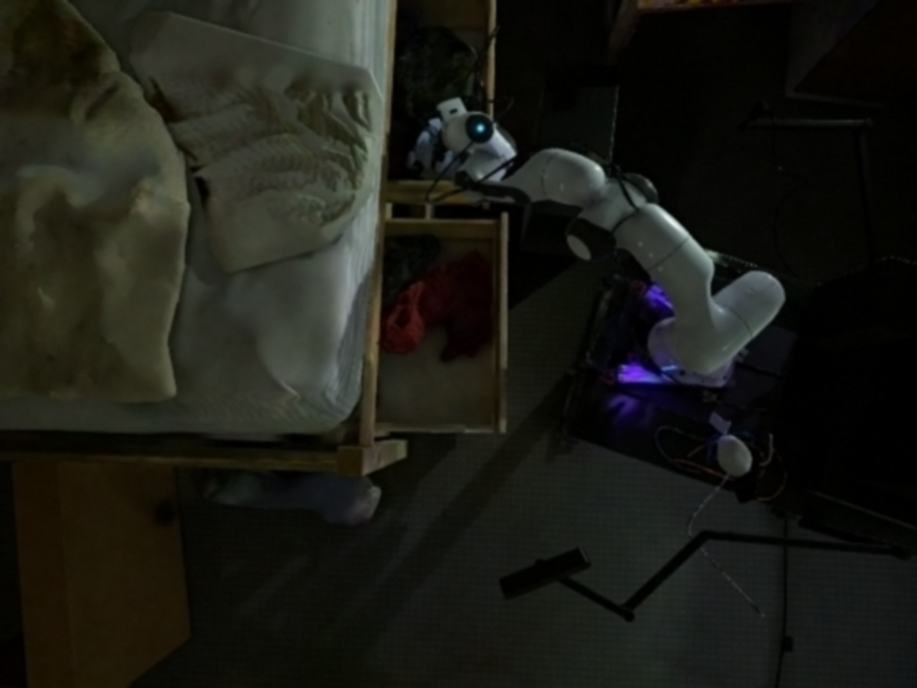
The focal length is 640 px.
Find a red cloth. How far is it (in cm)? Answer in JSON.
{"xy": [470, 316], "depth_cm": 187.1}
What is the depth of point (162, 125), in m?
1.316
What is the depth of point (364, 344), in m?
1.519
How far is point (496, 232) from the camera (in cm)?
180.3
